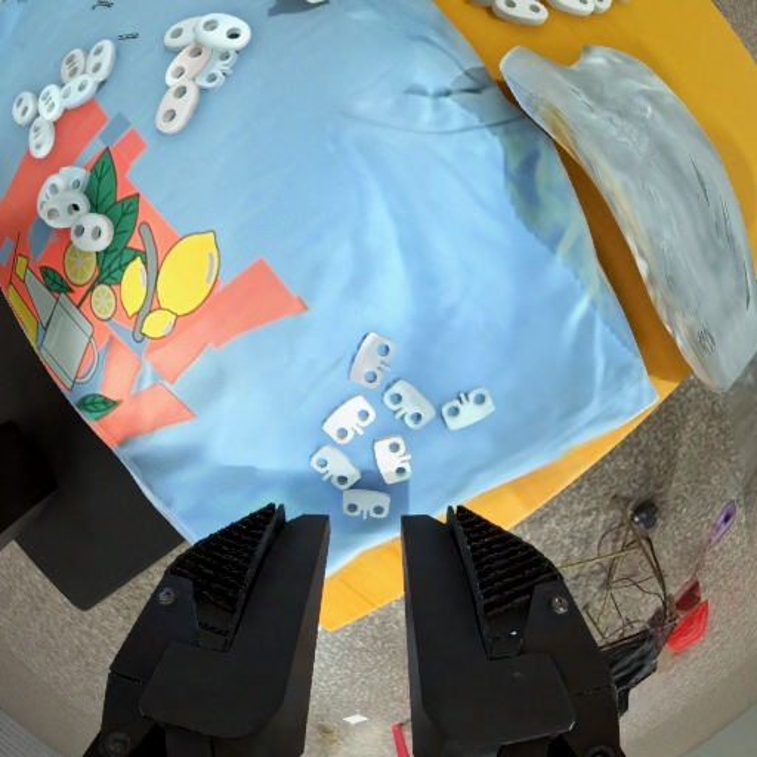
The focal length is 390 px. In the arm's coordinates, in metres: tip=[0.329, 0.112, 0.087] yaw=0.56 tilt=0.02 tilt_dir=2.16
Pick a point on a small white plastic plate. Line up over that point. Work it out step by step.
Small white plastic plate: pixel (467, 416)
Where the gripper would land: (366, 497)
Offset right in the image ≈ 0.036 m
Offset up in the image ≈ 0.033 m
Image right, in the arm's axes = (cos(yaw), sin(yaw)) = (cos(0.56), sin(0.56)) = (0.847, 0.531)
Image up, in the arm's axes = (-sin(yaw), cos(yaw)) = (-0.531, 0.847)
Move = offset right × image right + offset up × image up = 0.036 × (0.847, 0.531) + 0.033 × (-0.531, 0.847) = (0.013, 0.047) m
Target = tip + move = (0.329, 0.112) + (0.013, 0.047) = (0.342, 0.159) m
Length of the move = √(0.013² + 0.047²) = 0.049 m
Lined up before moving (within 0.02 m)? 0.049 ≥ 0.02, so no
